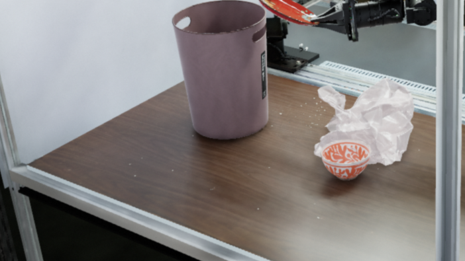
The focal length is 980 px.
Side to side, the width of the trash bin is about 0.20 metres.
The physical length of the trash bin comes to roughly 0.35 metres.
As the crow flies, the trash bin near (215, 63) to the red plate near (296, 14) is 0.22 metres.
